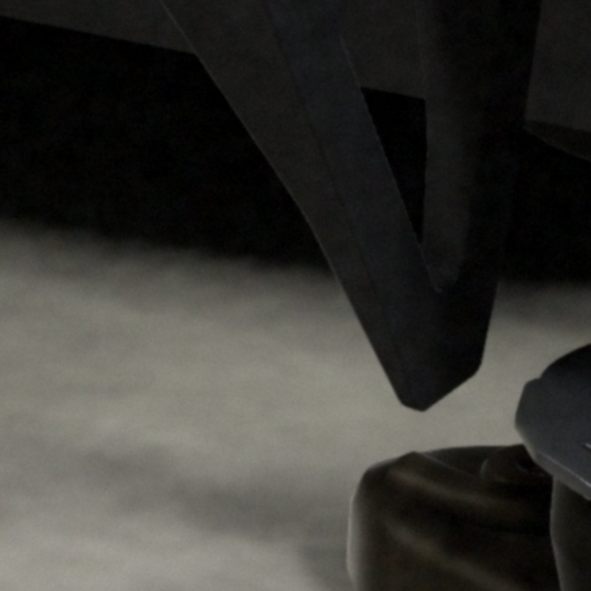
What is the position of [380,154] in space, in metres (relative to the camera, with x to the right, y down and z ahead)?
(0.010, -0.017, 0.549)

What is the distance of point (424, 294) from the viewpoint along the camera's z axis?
0.563m

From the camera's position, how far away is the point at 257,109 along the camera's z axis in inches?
21.25

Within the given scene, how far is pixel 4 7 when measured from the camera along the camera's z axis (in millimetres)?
708

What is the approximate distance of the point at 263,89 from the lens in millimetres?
536

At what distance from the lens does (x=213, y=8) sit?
0.530 metres

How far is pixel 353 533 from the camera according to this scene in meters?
0.595

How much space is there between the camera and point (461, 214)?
0.569 metres

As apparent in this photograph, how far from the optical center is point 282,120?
1.767 feet

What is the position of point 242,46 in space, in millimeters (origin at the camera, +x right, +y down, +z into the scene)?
(-6, -29, 532)

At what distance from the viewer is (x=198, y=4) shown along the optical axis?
0.531m
